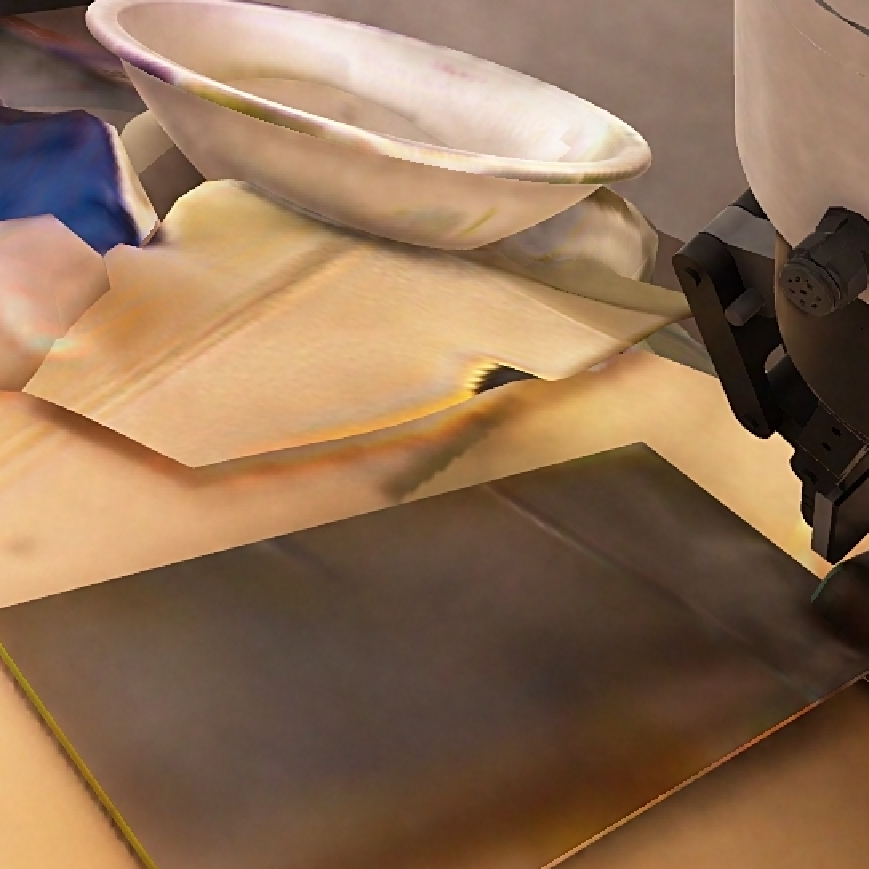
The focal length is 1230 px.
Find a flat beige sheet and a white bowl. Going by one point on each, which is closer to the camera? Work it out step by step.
Flat beige sheet: pixel (258, 368), depth ≈ 32.8 cm
White bowl: pixel (527, 157), depth ≈ 50.2 cm
Depths: 32.8 < 50.2
Closer to the camera: flat beige sheet
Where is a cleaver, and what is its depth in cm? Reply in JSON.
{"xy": [356, 660], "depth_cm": 25.1}
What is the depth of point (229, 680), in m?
0.235
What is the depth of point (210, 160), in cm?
40.9
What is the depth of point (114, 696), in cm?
22.3
